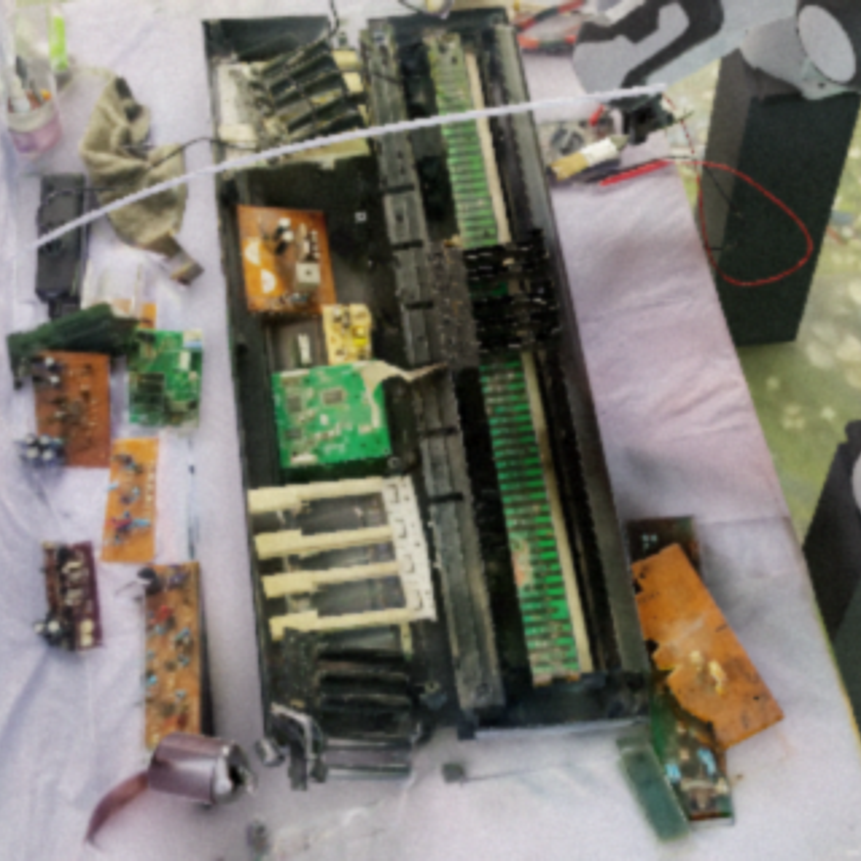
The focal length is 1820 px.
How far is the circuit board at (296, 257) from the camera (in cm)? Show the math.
Actual span ≈ 10.4 cm
Edges: (242, 263), (327, 254)
Span in the image = √((327 - 242)² + (263 - 254)²) = 85 px
Depth = focal length · actual span / span in the image = 1820 · 10.4 / 85 = 222.7 cm
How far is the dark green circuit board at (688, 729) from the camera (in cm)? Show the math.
Actual span ≈ 5.9 cm
Edges: (654, 746), (707, 721)
Span in the image = √((707 - 654)² + (746 - 721)²) = 59 px
Depth = focal length · actual span / span in the image = 1820 · 5.9 / 59 = 182.0 cm
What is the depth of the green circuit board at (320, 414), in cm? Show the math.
Actual span ≈ 11.8 cm
Edges: (277, 421), (384, 406)
Span in the image = √((384 - 277)² + (421 - 406)²) = 108 px
Depth = focal length · actual span / span in the image = 1820 · 11.8 / 108 = 198.9 cm
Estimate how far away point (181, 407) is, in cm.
201.6
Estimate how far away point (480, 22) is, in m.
2.24
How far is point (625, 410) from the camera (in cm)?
198.4
